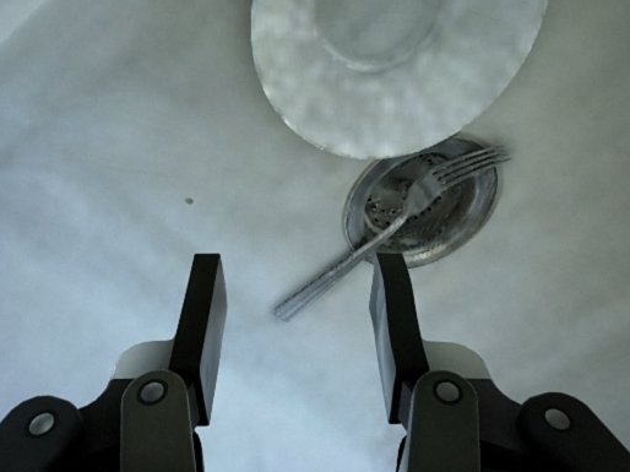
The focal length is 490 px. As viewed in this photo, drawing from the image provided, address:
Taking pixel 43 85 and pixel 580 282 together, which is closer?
pixel 43 85

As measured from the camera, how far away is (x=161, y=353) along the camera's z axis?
10.4 cm

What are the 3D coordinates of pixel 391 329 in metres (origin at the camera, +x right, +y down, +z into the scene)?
(0.017, 0.020, 0.107)

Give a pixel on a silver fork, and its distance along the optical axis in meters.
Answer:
[332,276], 0.364 meters

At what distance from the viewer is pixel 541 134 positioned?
0.330 m

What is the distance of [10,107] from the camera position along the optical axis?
22.5cm

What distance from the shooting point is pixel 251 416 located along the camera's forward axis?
35.0 cm

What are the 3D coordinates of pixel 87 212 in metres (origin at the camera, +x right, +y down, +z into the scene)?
(-0.132, -0.014, 0.276)

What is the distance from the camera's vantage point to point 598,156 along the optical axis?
0.352m

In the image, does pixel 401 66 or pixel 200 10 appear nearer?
pixel 200 10

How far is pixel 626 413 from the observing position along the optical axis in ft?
1.430

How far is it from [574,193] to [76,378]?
13.97 inches

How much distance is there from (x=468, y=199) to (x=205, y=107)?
210 mm

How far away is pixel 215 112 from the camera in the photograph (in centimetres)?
26.6

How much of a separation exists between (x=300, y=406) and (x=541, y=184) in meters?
0.261

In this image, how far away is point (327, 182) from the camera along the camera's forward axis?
1.037ft

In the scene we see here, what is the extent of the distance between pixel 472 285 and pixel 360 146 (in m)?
0.212

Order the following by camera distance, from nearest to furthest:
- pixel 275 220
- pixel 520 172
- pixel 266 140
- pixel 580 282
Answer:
pixel 266 140 < pixel 275 220 < pixel 520 172 < pixel 580 282
